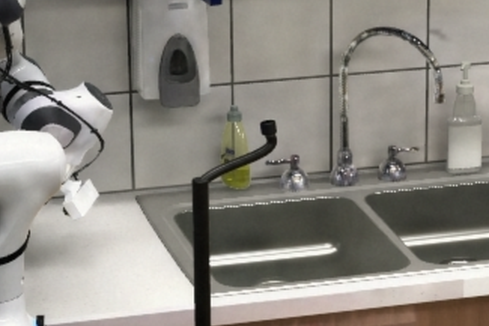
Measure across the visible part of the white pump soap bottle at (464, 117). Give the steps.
Real size ≈ 22.8 cm
Opposite edges: (464, 61), (464, 172)
Apparent size = 172 − 61 = 111 px
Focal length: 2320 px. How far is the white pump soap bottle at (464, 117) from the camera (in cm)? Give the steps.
Depth = focal length × real size ÷ apparent size = 2320 × 22.8 ÷ 111 = 476.5 cm
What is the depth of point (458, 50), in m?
4.652
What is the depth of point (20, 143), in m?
3.450
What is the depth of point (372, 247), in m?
4.395
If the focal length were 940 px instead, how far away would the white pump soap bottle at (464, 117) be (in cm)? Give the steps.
Depth = focal length × real size ÷ apparent size = 940 × 22.8 ÷ 111 = 193.1 cm
